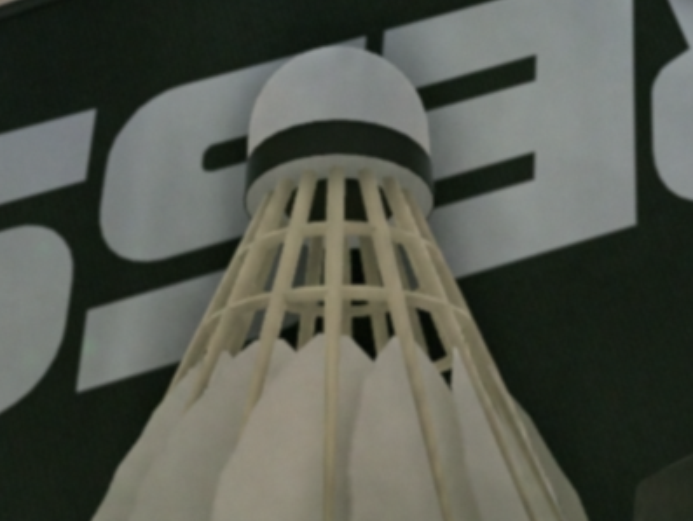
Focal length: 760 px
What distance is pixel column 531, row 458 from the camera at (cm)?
Approx. 8.1 cm

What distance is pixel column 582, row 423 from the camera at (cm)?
Approx. 11.5 cm

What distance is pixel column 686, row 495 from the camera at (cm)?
Approx. 6.6 cm

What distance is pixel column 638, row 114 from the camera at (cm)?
Approx. 12.8 cm

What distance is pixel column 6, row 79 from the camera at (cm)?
Approx. 13.0 cm

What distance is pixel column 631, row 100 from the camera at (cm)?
Approx. 12.8 cm

